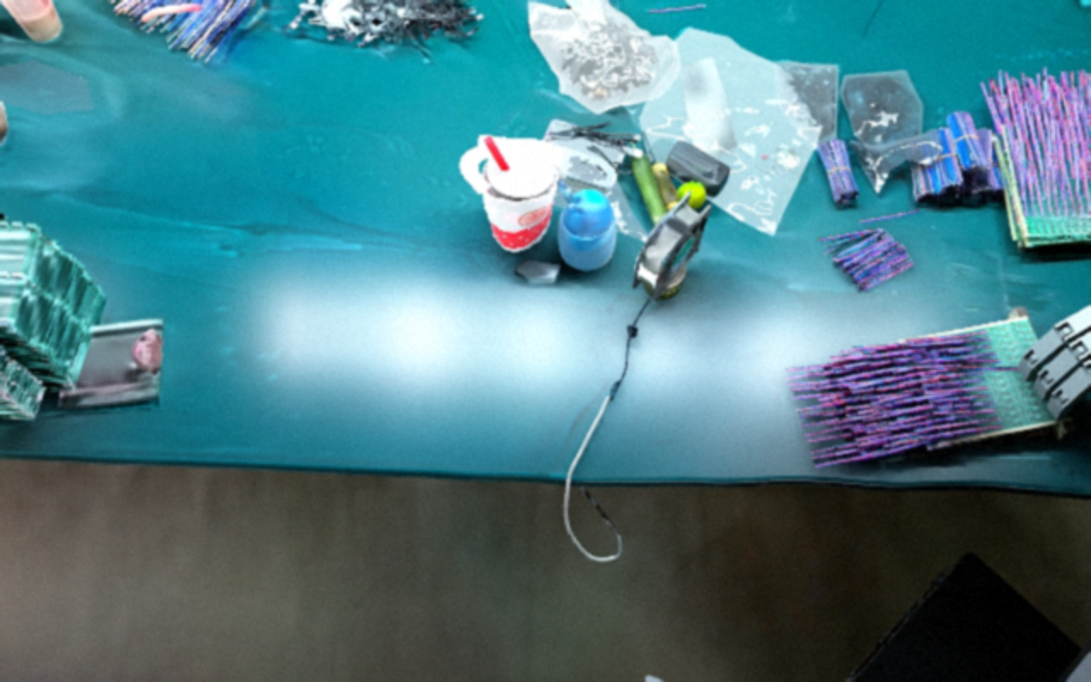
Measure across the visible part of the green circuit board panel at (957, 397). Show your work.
True span ~ 16.3 cm
Edges: (945, 332), (966, 441)
Span in pixels = sqrt((966 - 945)**2 + (441 - 332)**2) = 111 px
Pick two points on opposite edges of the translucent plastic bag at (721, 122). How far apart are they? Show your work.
True span ~ 26.1 cm
Edges: (660, 93), (807, 163)
Span in pixels = sqrt((807 - 660)**2 + (163 - 93)**2) = 163 px
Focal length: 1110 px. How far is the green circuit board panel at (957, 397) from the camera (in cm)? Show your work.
Depth = focal length * true span / span in pixels = 1110 * 16.3 / 111 = 163.0 cm
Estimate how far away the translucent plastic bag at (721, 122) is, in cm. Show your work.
Depth = focal length * true span / span in pixels = 1110 * 26.1 / 163 = 177.7 cm
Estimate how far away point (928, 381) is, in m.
1.562
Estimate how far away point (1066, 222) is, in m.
1.662
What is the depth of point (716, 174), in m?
1.702
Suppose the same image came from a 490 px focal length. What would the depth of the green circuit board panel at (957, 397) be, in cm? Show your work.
Depth = focal length * true span / span in pixels = 490 * 16.3 / 111 = 72.0 cm
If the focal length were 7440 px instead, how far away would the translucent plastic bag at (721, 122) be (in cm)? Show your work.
Depth = focal length * true span / span in pixels = 7440 * 26.1 / 163 = 1191.3 cm
